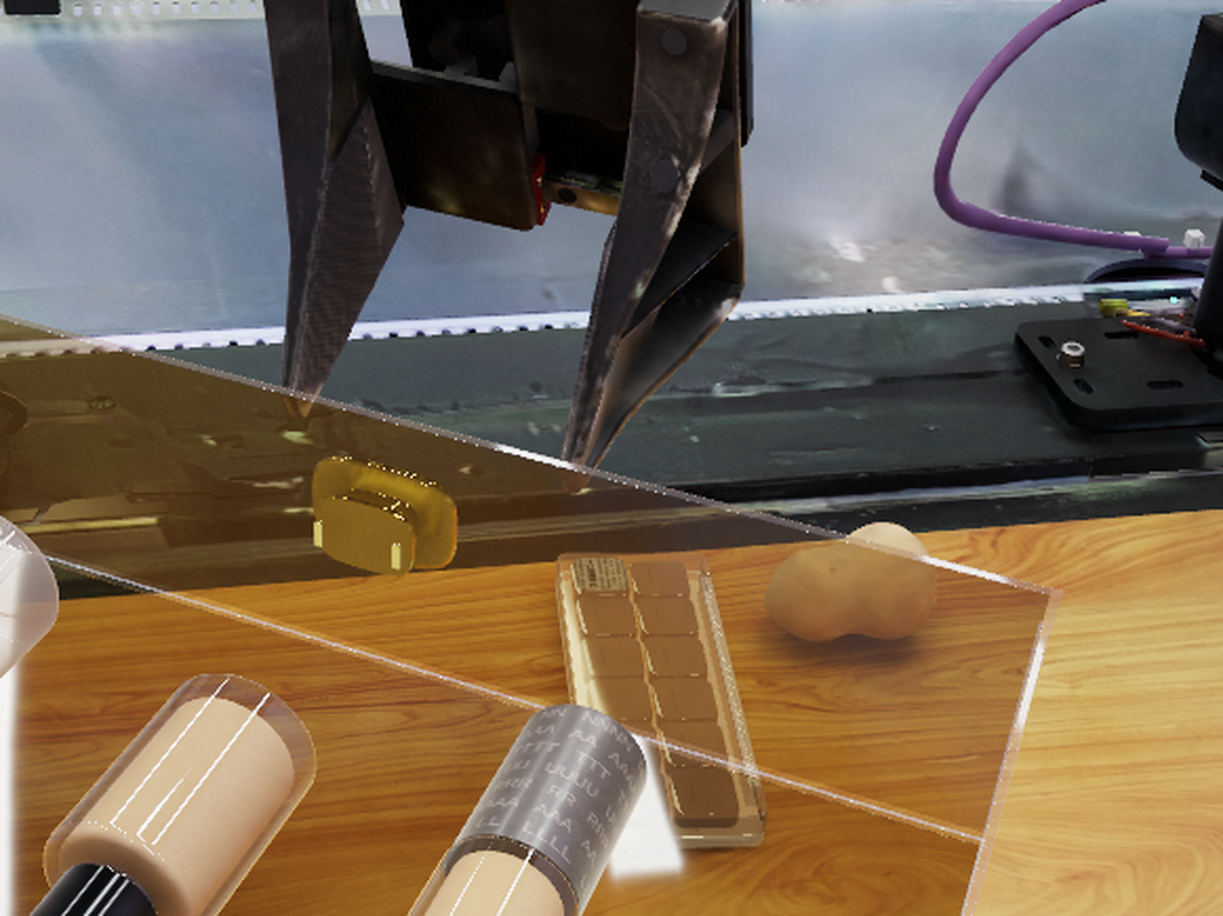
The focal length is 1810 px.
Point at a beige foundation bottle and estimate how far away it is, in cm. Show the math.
Pixel: (110, 870)
Edge pixels: (97, 781), (237, 885)
Size in pixels = sqrt((237 - 97)^2 + (885 - 781)^2) = 174 px
True size ≈ 3.6 cm
Distance = focal length * true size / size in pixels = 1810 * 3.6 / 174 = 37.4 cm
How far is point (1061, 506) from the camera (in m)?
0.713
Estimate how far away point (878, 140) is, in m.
0.952
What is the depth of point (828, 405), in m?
0.739
